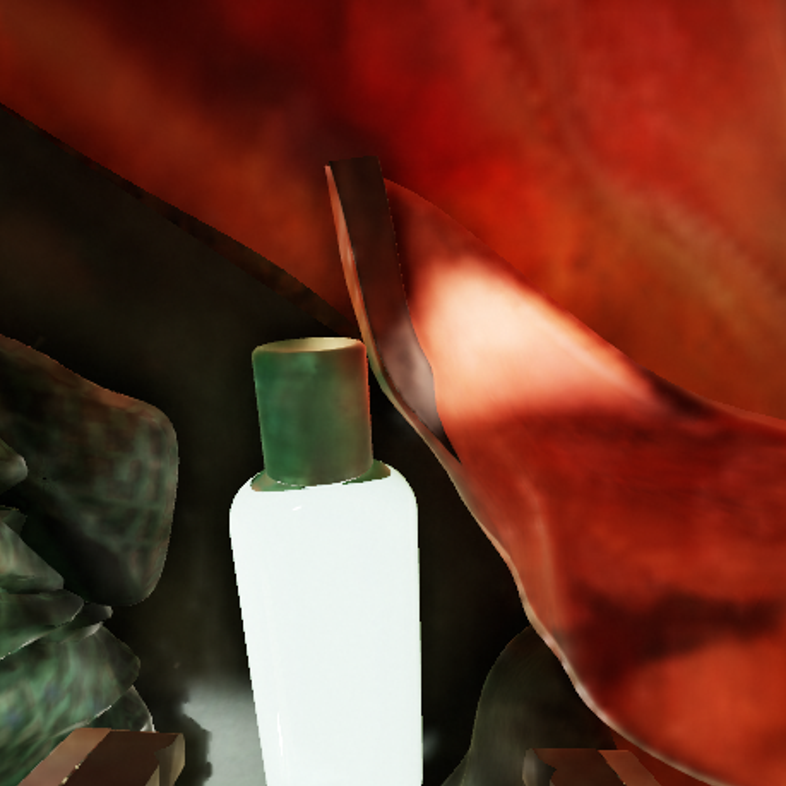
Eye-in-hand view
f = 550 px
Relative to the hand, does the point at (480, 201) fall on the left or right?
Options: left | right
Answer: right
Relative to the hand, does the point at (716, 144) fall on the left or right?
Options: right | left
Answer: right
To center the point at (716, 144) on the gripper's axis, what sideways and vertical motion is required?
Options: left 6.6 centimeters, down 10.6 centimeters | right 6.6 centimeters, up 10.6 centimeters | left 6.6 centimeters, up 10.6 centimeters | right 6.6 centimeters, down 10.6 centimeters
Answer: right 6.6 centimeters, up 10.6 centimeters
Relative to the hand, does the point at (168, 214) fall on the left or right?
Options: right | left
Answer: left
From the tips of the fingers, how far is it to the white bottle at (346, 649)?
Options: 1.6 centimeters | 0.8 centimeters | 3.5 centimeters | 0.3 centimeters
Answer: 3.5 centimeters
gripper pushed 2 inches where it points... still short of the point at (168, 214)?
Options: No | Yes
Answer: No
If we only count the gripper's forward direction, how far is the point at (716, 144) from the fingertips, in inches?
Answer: 0.6 inches
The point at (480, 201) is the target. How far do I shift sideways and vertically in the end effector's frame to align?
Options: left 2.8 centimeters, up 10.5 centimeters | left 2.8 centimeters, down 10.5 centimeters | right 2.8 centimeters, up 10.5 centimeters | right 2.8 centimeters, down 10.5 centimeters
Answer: right 2.8 centimeters, up 10.5 centimeters
